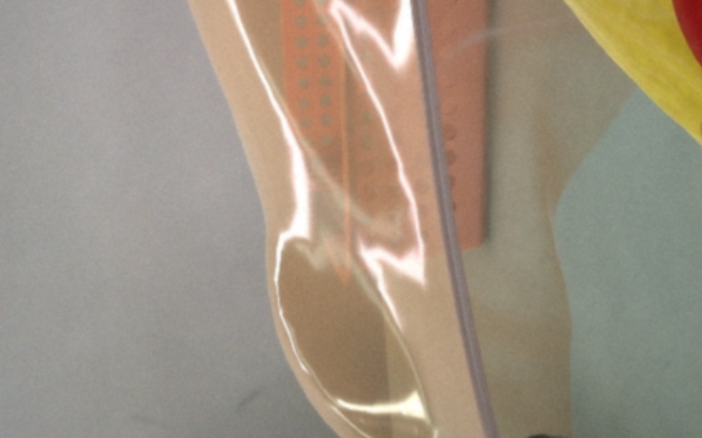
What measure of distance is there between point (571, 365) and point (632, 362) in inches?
2.57

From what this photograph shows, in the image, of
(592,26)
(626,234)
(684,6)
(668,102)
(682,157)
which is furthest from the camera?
(626,234)

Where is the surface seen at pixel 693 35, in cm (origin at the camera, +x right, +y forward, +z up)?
(6.0, 18.0, 3.2)

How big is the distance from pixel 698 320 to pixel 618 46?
0.566 ft

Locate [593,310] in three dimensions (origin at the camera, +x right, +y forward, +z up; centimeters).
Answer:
(10.9, 46.1, -4.1)

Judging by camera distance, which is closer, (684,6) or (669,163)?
(684,6)

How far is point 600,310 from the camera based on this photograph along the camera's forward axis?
0.454m

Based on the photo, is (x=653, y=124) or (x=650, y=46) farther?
(x=653, y=124)

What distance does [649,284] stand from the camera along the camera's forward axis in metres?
0.407

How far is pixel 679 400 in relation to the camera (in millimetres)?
394

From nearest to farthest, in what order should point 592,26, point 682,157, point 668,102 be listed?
point 668,102 < point 592,26 < point 682,157

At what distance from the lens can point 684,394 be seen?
0.389 metres

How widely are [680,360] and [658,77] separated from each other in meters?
0.198

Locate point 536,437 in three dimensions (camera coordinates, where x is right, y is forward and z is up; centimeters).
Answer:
(2.0, 11.1, -2.4)

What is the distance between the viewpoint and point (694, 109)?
0.211m

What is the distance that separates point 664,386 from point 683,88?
221mm

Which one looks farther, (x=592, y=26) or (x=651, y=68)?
(x=592, y=26)

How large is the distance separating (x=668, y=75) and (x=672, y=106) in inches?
0.48

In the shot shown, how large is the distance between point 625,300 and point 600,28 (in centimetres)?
21.3

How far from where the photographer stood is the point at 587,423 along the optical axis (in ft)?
1.584

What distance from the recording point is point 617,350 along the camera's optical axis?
1.451 ft

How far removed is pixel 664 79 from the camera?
21.8 cm

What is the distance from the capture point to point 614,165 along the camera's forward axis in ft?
1.396
